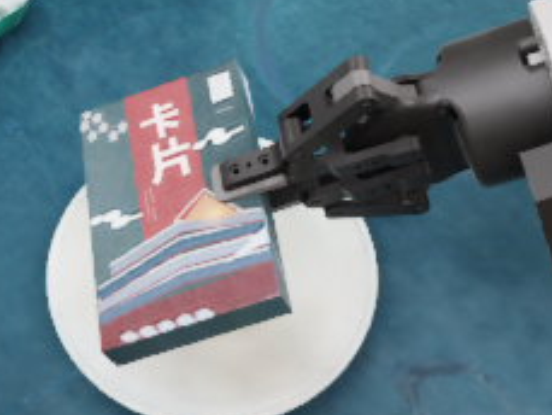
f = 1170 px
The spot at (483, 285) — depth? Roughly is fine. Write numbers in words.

Seventy-three centimetres.

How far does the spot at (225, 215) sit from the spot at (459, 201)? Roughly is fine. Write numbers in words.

Twenty-two centimetres.

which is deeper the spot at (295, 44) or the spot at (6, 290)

The spot at (295, 44).

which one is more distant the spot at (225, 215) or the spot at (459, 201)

The spot at (459, 201).

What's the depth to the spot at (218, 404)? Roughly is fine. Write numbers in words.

Sixty-six centimetres.

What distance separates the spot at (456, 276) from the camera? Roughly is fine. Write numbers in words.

Seventy-three centimetres.

